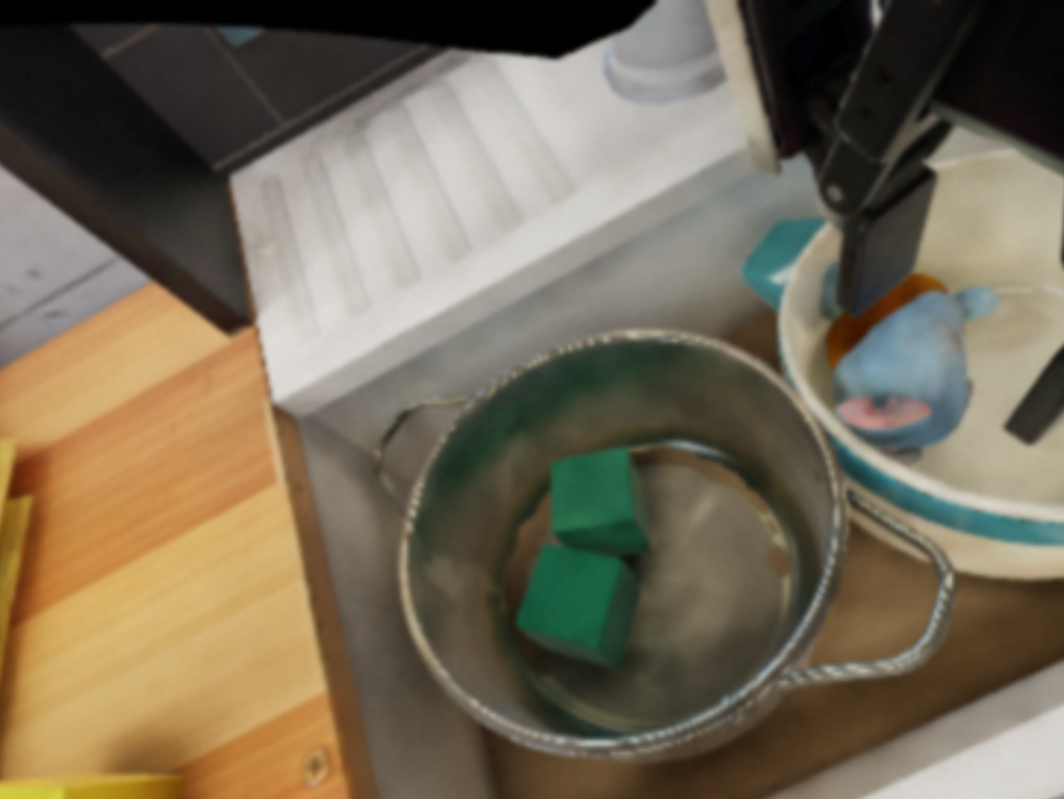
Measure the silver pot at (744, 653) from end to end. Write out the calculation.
Real span ≈ 12.7 cm
Edges: (410, 635), (842, 467)
Apparent span = √((842 − 410)² + (635 − 467)²) = 464 px
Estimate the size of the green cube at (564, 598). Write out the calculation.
Real span ≈ 3.9 cm
Edges: (527, 588), (633, 618)
Apparent span = √((633 − 527)² + (618 − 588)²) = 110 px
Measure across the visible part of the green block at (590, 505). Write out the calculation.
Real span ≈ 3.5 cm
Edges: (551, 510), (645, 499)
Apparent span = √((645 − 551)² + (510 − 499)²) = 95 px
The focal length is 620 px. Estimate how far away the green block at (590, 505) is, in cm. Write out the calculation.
Depth = focal length × real span ÷ apparent span = 620 × 3.5 ÷ 95 = 22.8 cm
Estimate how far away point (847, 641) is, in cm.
19.4
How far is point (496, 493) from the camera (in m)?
0.240
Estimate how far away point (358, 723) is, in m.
0.148
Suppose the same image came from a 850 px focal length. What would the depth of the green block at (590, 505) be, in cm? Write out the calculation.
Depth = focal length × real span ÷ apparent span = 850 × 3.5 ÷ 95 = 31.3 cm
